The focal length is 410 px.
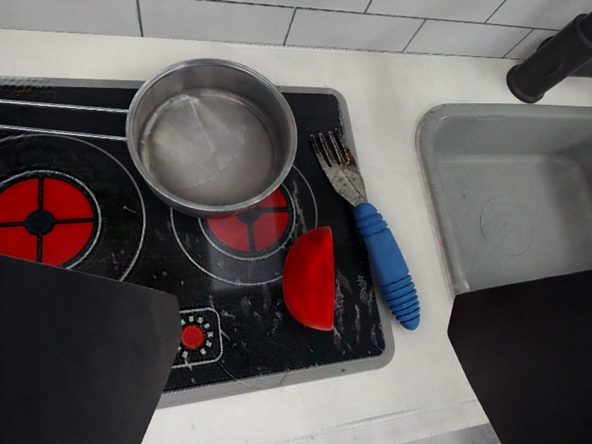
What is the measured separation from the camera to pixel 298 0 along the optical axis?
267mm

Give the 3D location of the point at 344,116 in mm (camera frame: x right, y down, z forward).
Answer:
(35, -76, 296)

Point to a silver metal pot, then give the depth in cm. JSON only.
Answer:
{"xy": [218, 122], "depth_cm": 26.9}

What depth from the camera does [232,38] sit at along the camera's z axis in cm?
29.2

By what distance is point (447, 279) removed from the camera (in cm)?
28.4

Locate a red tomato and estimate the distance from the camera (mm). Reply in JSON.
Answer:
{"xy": [310, 274], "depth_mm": 208}

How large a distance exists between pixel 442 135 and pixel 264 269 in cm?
20.2

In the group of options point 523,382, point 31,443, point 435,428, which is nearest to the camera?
point 31,443

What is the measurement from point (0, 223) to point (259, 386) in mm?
165

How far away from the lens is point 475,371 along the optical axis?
0.268 ft

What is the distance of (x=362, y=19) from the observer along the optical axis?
0.958 feet

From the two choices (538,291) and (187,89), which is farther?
(187,89)

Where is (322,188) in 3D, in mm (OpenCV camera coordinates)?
(18, -22, 275)

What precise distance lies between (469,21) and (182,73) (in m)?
0.22

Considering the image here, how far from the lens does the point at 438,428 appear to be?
0.25 metres

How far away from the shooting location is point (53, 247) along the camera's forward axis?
0.22m

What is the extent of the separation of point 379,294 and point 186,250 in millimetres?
123

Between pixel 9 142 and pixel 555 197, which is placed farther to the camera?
pixel 555 197

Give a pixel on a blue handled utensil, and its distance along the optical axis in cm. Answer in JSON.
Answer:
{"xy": [381, 247], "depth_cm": 25.8}

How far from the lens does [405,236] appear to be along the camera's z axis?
0.28 m
